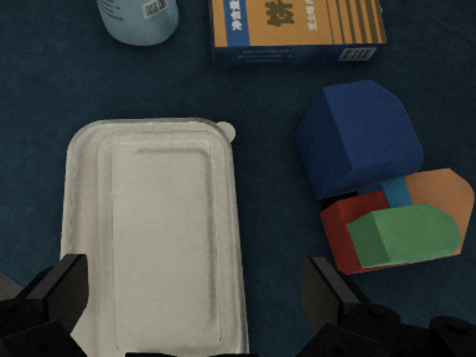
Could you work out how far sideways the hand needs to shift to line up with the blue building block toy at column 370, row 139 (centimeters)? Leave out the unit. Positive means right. 11.2
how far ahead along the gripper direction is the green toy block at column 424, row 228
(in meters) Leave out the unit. 0.066
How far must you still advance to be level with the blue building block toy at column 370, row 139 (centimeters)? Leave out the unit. 9.8
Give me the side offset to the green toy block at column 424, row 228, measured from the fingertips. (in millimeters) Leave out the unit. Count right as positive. 135
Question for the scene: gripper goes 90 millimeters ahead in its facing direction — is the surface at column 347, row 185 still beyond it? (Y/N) Y.
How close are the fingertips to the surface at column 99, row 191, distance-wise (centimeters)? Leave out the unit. 11.5
